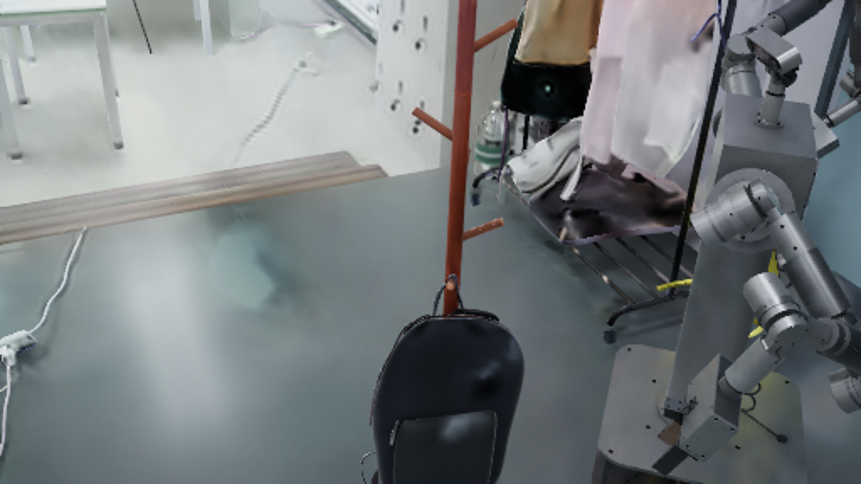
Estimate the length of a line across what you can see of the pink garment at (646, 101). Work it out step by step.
Actual size ≈ 37.7 cm
Edges: (590, 89), (702, 113)
Size in the image = √((702 - 590)² + (113 - 89)²) = 115 px
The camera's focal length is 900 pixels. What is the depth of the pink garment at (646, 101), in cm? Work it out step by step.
Distance from the camera = focal length · actual size / size in the image = 900 · 37.7 / 115 = 295.0 cm
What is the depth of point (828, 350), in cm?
131.8
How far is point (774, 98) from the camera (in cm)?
185.4
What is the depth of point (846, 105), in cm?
249.3
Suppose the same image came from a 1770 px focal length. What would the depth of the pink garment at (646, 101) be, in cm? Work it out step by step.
Distance from the camera = focal length · actual size / size in the image = 1770 · 37.7 / 115 = 580.3 cm
